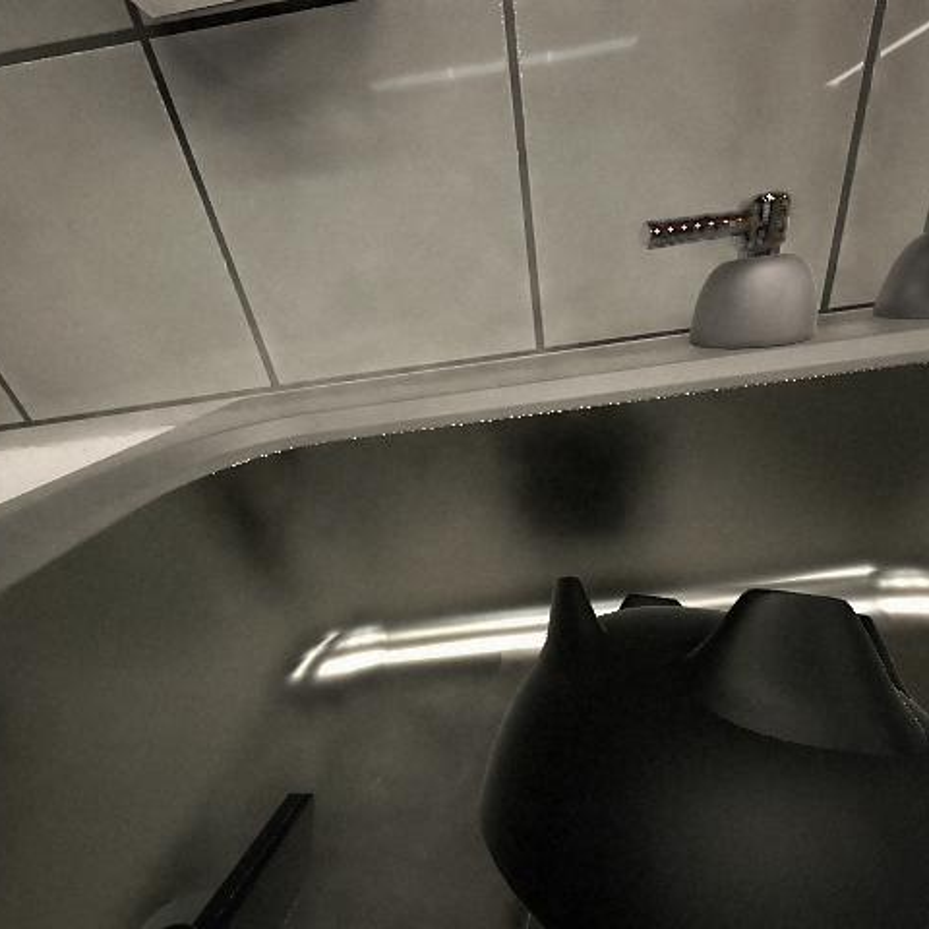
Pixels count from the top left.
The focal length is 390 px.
Q: lateral offset of the faucet handle at <759, 223> from the end effector's fingertips. Measure in centimetres.
Answer:
12.9 centimetres right.
What's the distance to the faucet handle at <759, 223> from the camera position, in centimetres?
Answer:
18.1 centimetres.
